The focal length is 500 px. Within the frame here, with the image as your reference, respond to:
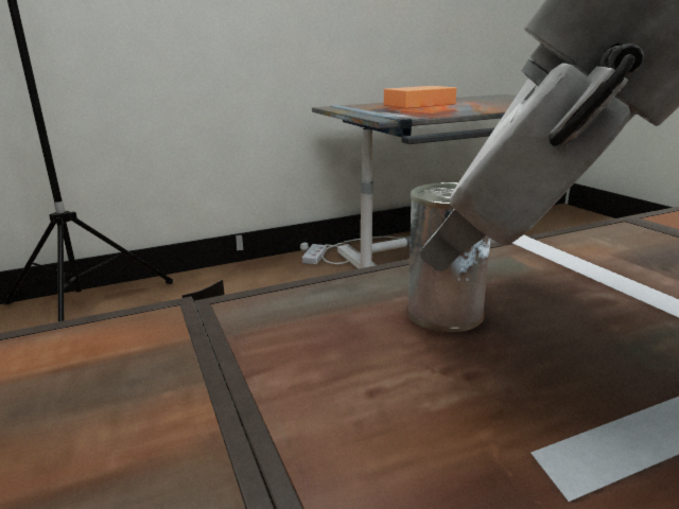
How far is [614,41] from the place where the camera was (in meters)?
0.232

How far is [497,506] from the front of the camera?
0.678 ft

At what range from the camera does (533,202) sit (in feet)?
0.702

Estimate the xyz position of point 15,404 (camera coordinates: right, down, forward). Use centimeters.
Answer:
(-18.0, 8.3, 26.8)

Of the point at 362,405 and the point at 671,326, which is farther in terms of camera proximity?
the point at 671,326

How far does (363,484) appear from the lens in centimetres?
21.7

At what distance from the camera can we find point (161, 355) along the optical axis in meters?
0.312

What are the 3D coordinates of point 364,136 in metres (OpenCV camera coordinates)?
(0.100, -0.479, 2.030)

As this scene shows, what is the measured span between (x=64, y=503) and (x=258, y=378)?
0.371 ft

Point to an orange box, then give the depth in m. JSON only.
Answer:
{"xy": [448, 95], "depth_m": 2.139}

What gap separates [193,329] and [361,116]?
64.08 inches

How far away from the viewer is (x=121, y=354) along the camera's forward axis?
31.4 centimetres

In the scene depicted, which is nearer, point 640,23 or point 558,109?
point 558,109

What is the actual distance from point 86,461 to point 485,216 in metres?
0.215

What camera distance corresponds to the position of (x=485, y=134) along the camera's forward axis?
1817mm

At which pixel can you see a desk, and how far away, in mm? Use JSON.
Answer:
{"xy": [396, 124], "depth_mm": 1705}

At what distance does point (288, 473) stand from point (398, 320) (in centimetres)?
15.3

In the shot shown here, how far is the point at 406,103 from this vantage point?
6.735 ft

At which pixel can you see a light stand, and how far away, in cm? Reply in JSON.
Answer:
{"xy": [62, 222], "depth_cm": 175.6}

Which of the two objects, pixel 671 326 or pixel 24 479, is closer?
pixel 24 479
